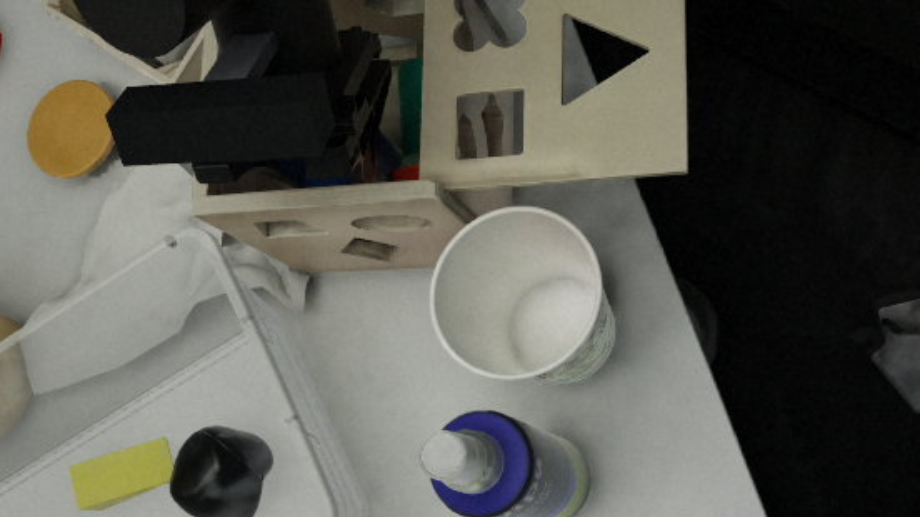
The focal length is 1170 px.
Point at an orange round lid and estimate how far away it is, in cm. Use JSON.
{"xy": [62, 145], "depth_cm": 81.9}
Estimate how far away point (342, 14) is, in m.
0.672
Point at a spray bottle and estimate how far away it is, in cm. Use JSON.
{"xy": [524, 484], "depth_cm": 53.5}
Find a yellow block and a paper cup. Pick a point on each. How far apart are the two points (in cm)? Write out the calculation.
Yellow block: pixel (110, 487), depth ≈ 74.8 cm
Paper cup: pixel (495, 286), depth ≈ 65.4 cm
Difference in the image plane ≈ 27.0 cm
Depth difference = 74.8 - 65.4 = 9.4 cm
Distance = √(difference in the image plane² + depth difference²) = √(27.0² + 9.4²) = 28.6 cm
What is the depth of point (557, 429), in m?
0.672
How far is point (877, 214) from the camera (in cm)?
129.8
